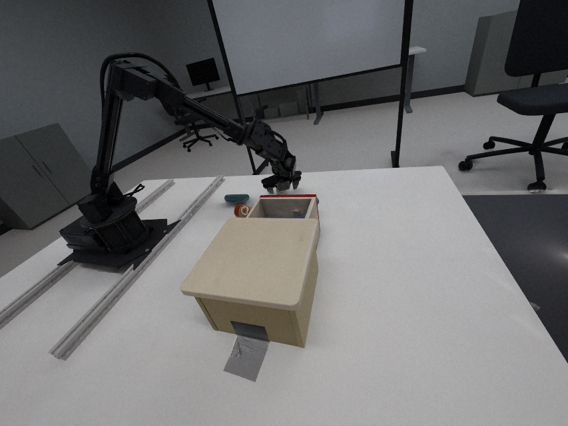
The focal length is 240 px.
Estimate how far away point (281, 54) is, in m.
1.755
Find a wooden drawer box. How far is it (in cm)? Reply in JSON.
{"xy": [278, 291], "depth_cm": 25.7}
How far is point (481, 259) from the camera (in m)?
0.359
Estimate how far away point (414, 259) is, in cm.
38.3
